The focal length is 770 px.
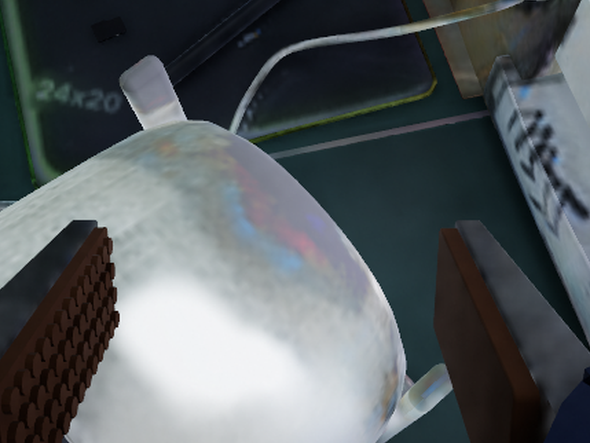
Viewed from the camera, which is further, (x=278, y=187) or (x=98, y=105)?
(x=98, y=105)

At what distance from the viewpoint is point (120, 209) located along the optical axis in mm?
163

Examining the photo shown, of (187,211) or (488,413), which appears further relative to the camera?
(187,211)

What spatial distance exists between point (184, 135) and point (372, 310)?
0.194ft

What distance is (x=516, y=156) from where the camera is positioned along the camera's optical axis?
0.34 m

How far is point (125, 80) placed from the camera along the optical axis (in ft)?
0.63

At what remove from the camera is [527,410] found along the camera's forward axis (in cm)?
8.8

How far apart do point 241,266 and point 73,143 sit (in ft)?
0.74

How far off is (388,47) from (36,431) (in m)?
0.31

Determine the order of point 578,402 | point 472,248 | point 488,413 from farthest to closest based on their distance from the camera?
point 472,248
point 488,413
point 578,402

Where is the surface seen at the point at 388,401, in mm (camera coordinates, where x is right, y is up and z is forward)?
(22, -42, 183)

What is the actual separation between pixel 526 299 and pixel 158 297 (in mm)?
72

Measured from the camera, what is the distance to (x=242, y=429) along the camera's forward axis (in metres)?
0.15

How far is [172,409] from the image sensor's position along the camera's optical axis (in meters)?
0.14

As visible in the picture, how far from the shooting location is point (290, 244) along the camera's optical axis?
16.3 centimetres

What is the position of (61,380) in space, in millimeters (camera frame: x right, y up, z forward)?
(-34, -23, 113)

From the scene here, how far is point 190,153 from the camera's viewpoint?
0.17 m
